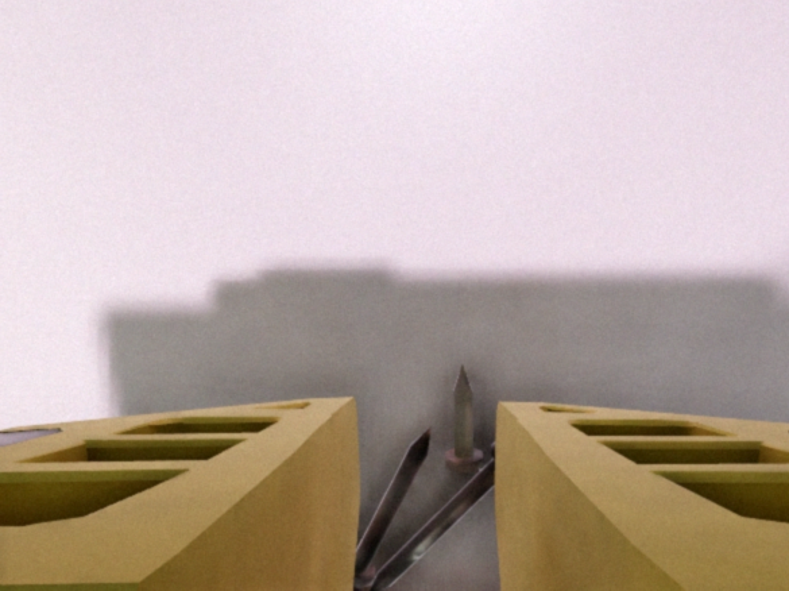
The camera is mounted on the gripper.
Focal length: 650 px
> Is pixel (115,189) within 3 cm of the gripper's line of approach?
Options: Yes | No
No
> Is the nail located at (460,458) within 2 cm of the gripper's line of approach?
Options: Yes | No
Yes
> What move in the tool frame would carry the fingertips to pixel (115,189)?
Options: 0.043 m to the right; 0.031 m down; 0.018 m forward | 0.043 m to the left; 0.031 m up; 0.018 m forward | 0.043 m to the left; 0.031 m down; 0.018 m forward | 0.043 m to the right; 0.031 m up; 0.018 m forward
0.043 m to the left; 0.031 m up; 0.018 m forward
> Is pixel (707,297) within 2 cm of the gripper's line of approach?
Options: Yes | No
No
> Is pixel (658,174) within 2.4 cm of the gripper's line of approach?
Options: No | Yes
No
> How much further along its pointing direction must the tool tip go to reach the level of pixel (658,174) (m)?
0.016 m
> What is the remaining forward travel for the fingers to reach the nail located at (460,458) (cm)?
1.3 cm
